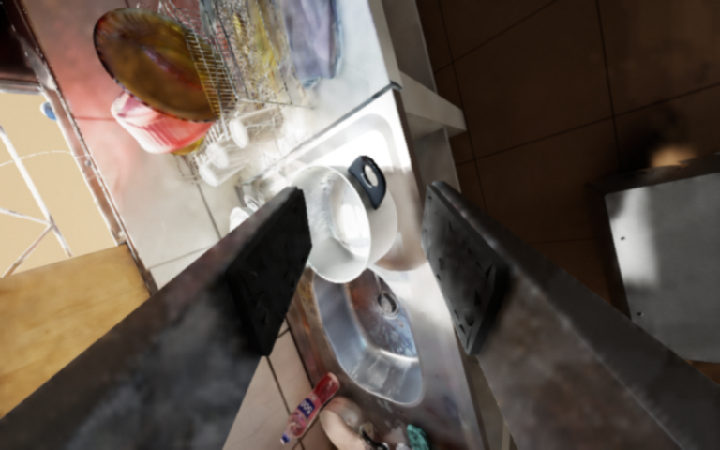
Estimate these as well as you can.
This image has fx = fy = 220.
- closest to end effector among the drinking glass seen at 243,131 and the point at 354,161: The point at 354,161
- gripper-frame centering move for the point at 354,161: 16 mm to the left / 35 mm down
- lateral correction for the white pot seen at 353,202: Left
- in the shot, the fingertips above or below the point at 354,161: Below
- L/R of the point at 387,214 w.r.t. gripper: Right
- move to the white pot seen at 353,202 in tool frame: 24 mm to the left / 147 mm down / 382 mm forward
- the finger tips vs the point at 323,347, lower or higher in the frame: Higher
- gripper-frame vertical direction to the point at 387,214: Down
